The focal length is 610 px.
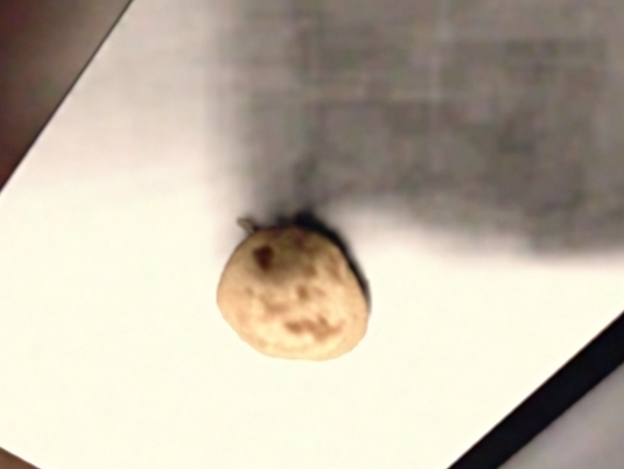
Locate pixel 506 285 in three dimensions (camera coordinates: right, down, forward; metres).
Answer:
(0.052, 0.013, 0.165)

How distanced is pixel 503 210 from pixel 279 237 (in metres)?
0.057

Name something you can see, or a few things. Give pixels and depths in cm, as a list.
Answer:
- round cookie (273, 309): 15.6 cm

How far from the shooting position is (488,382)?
17.9 cm

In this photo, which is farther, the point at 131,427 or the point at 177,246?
the point at 131,427

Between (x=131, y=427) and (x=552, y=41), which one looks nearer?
(x=552, y=41)

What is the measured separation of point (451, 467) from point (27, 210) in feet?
0.466

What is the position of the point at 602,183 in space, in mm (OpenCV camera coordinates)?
(73, -13, 153)

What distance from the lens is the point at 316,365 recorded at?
0.176m

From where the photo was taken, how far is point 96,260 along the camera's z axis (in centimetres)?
16.0

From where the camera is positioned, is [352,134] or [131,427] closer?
[352,134]

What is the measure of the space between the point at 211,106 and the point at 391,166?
46mm

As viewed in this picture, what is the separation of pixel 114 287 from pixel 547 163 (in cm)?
11.6

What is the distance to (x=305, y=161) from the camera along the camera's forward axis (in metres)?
0.149

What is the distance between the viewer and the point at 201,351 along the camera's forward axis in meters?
0.173

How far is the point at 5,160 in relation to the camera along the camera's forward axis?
0.492ft

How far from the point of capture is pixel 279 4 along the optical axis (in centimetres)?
13.2

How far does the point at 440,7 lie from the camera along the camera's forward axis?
13.3cm
